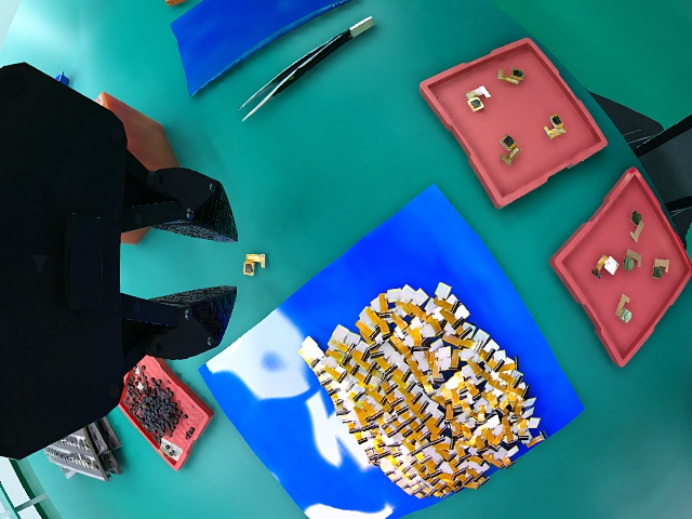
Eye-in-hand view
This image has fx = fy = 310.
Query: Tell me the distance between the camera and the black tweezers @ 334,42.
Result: Approx. 0.199 m.
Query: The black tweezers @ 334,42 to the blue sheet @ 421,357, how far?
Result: Approx. 0.233 m.
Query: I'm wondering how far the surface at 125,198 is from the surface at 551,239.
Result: Approx. 0.227 m.
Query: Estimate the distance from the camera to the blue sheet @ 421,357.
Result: Approx. 0.186 m.
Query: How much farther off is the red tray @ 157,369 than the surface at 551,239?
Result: Approx. 0.065 m.
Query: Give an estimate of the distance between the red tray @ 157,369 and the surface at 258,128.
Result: Approx. 0.227 m.
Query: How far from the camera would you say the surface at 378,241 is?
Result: Approx. 0.196 m.
